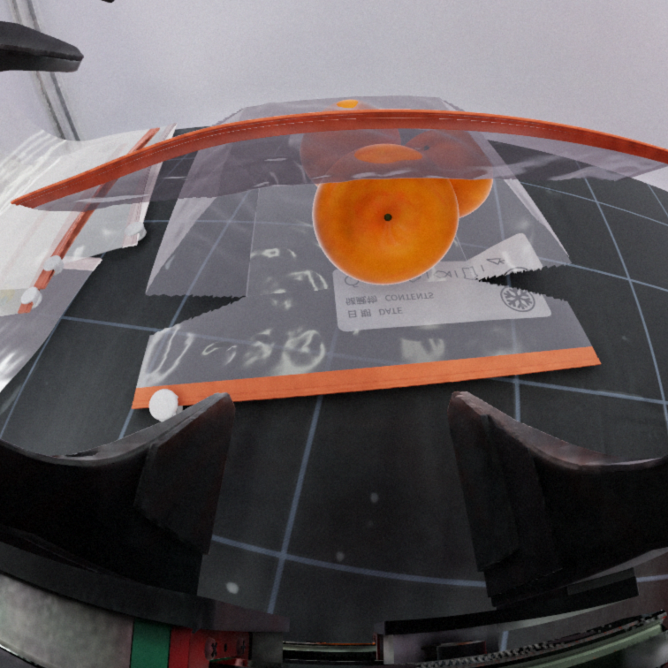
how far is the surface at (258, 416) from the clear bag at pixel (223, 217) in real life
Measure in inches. Roughly 6 inches in a straight line.
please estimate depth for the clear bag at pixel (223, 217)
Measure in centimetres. Estimated at 27 centimetres.
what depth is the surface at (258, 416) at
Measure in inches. Approximately 8 inches.
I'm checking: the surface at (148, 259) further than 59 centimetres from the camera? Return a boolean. false
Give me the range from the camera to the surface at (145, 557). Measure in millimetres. 77 millimetres from the camera.
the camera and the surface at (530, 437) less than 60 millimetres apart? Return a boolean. false
